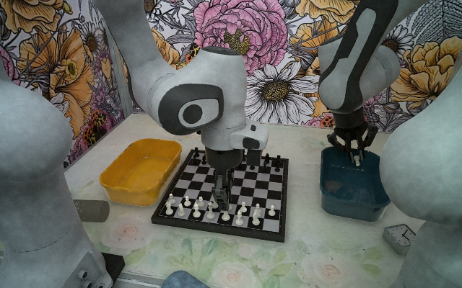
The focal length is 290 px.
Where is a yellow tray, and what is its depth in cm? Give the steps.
Location: (149, 180)
Edge pixels: (114, 202), (175, 141)
Span in the image = √((175 − 114)² + (202 − 141)²) = 86 px
Physical span ≈ 25.3 cm
Distance from the camera = focal length × physical span ÷ span in the image = 290 × 25.3 ÷ 86 = 85.3 cm
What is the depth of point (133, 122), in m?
1.169
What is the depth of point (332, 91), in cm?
58.0
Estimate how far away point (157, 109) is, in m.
0.444
